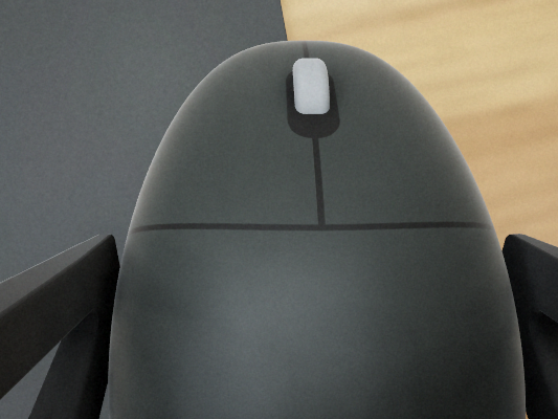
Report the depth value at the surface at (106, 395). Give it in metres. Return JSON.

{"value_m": 0.166}

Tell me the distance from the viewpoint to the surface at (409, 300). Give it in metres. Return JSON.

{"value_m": 0.072}

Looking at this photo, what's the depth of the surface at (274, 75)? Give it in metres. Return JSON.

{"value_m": 0.101}

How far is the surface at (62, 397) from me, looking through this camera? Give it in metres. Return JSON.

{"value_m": 0.083}

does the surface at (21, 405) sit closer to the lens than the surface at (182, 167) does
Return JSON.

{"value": false}

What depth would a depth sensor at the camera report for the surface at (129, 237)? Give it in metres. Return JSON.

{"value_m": 0.093}

